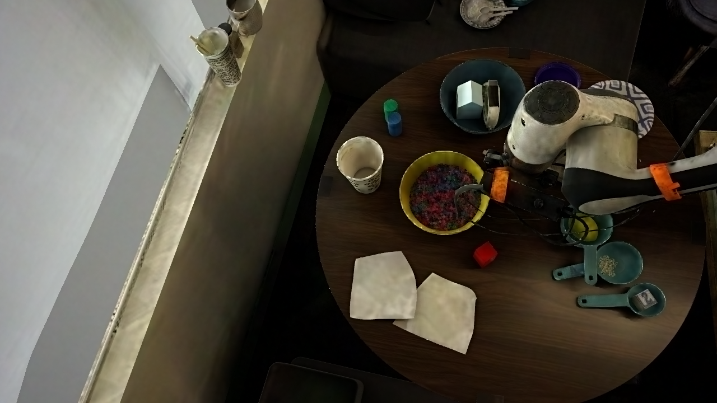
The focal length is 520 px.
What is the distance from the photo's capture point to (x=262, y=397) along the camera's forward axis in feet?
4.739

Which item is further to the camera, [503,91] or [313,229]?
[313,229]

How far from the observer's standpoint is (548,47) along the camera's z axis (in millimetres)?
1928

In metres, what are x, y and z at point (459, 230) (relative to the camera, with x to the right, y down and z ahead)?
(0.193, 0.055, 0.996)

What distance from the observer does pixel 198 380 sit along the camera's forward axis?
1.620 meters

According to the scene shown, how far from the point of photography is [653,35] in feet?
7.723

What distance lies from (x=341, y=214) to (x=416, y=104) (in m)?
0.300

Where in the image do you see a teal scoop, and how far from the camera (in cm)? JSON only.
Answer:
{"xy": [609, 300], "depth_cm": 95.7}

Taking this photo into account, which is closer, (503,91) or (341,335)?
(503,91)

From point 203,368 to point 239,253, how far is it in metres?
0.378

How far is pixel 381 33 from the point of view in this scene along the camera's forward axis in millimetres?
2025

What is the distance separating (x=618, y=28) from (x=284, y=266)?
159.0 cm

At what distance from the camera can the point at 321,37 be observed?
6.755 feet

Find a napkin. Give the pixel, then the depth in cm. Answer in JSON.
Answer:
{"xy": [441, 307], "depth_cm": 100.6}

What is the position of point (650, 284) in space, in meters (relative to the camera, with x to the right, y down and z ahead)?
(0.531, 0.152, 0.945)

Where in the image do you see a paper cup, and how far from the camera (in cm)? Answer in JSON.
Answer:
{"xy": [352, 163], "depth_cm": 107.9}

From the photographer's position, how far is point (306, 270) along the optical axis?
2.163 metres

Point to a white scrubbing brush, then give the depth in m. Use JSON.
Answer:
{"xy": [489, 117], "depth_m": 1.067}

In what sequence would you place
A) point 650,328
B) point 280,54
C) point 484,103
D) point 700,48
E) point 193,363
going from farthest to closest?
point 700,48, point 280,54, point 193,363, point 484,103, point 650,328

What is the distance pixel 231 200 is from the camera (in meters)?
1.589

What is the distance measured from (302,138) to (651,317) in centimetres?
150.0
